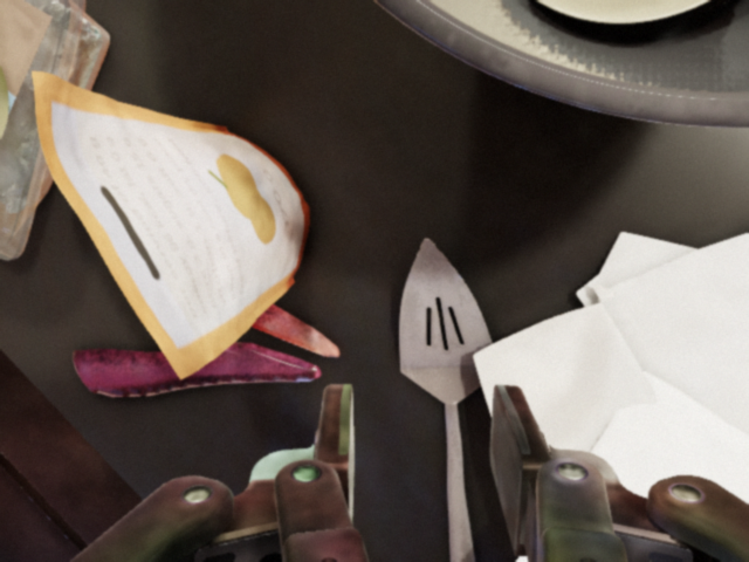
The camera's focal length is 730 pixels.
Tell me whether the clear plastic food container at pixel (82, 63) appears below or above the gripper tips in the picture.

Above

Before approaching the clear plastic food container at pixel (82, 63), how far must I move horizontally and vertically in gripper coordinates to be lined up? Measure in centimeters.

20.2 cm to the left, 7.8 cm up

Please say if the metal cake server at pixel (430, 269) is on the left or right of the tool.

Right

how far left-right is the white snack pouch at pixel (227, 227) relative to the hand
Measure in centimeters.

9.1 cm to the left

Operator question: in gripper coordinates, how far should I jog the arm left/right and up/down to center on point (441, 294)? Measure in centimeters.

2.9 cm to the right, 5.5 cm down

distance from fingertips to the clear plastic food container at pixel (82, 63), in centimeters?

Approx. 39.8 cm

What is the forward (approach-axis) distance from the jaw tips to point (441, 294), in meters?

Approx. 0.259 m

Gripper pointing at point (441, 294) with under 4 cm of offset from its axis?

No

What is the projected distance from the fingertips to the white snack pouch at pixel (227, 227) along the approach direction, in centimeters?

Approx. 22.2 cm

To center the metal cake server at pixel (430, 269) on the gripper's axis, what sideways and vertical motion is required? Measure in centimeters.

2.2 cm to the right, 3.9 cm down

